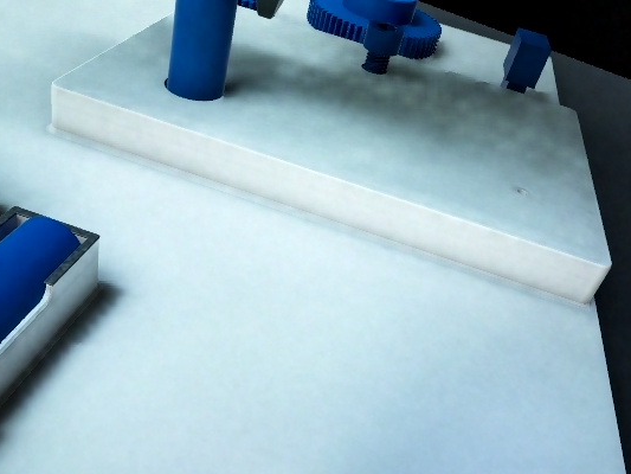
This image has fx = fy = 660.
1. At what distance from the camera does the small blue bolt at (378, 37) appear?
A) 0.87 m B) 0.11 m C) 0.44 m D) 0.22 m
D
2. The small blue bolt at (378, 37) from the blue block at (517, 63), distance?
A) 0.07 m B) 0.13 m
A
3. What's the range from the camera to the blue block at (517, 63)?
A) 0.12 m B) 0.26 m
B
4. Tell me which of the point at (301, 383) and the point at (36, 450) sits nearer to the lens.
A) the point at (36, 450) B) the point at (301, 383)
A
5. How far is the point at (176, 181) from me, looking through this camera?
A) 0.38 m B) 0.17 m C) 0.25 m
B
